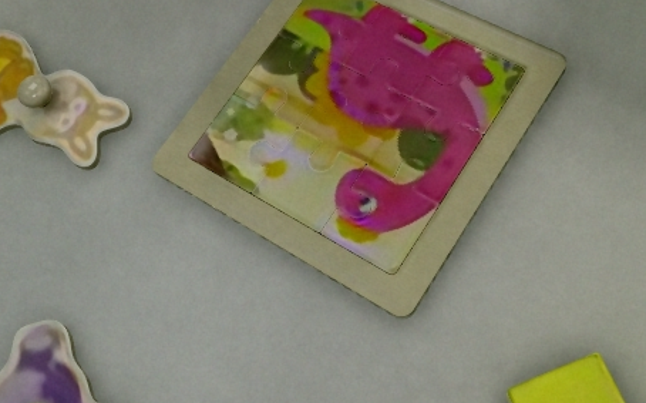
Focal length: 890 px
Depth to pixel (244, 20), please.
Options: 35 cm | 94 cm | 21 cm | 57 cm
35 cm

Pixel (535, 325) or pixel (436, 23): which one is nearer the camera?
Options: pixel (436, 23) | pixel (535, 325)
pixel (535, 325)

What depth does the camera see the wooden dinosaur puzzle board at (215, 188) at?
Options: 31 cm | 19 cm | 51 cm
31 cm

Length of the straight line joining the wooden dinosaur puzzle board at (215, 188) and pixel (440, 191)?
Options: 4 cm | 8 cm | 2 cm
8 cm

